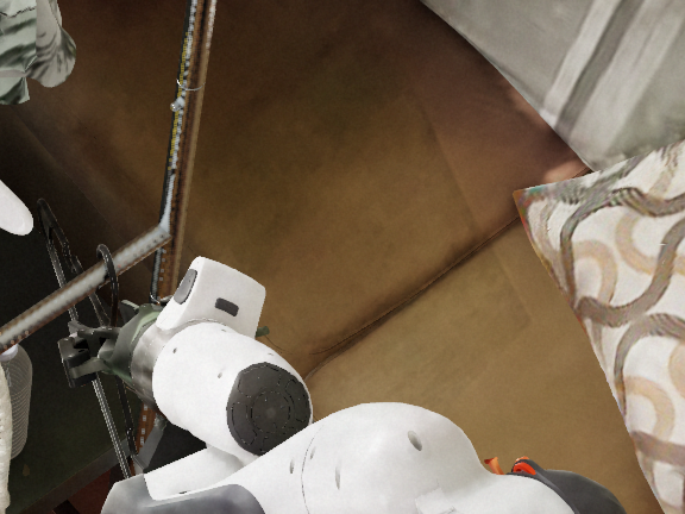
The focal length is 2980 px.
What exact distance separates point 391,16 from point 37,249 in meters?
0.528

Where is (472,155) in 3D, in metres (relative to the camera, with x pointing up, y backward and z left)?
(0.114, -3.351, -0.146)

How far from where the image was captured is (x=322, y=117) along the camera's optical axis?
11.065ft

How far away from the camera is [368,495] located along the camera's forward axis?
1999 mm

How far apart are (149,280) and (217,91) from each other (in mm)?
234

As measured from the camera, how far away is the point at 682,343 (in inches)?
121.41

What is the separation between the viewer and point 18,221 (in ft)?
6.900

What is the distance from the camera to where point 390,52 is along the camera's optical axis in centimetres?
343.8

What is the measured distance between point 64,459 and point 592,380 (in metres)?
0.587

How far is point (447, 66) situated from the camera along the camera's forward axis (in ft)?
11.244

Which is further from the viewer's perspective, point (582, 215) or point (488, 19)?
point (488, 19)

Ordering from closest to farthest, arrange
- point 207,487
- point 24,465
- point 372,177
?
point 207,487 → point 24,465 → point 372,177

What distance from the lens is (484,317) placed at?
3.253 m

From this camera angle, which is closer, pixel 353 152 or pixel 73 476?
pixel 73 476

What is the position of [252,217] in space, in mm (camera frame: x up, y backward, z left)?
(44, -3267, 98)

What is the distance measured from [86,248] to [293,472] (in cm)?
146.0

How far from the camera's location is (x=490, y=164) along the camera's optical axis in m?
3.346
